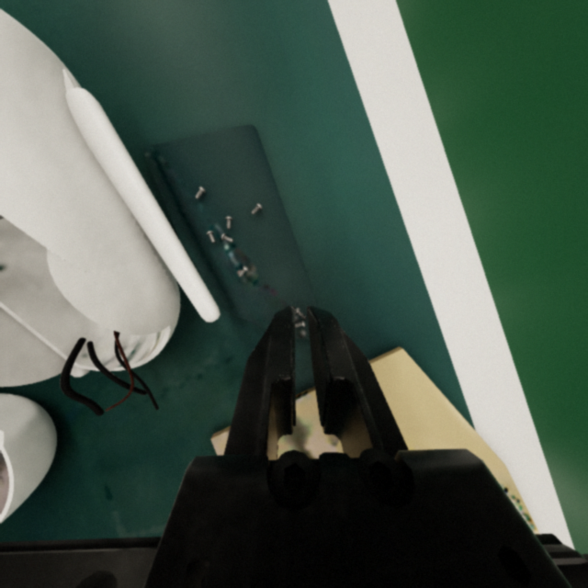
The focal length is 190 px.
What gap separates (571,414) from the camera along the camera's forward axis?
13.4cm

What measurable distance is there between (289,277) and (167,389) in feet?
0.374

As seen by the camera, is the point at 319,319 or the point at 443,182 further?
the point at 443,182

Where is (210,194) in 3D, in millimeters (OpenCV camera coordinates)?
(-53, -64, 123)

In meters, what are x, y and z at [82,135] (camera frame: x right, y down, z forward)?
(-0.089, -0.066, 0.080)

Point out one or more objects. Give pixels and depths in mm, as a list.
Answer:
- dark teal rectangle (276, 266): 125 mm

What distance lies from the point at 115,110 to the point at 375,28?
17.2 centimetres

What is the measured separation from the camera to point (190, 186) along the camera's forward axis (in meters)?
0.123

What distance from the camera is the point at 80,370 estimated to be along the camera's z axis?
0.344ft

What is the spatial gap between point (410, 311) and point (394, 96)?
13.8cm

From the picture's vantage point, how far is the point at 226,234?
12.4cm

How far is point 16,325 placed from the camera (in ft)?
0.296

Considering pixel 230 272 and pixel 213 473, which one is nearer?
pixel 213 473

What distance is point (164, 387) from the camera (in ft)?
0.434

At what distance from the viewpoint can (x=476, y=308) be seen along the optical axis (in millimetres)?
130

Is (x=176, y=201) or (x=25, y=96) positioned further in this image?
(x=176, y=201)

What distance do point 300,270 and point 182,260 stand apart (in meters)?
0.067

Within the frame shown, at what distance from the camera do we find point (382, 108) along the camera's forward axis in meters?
0.123
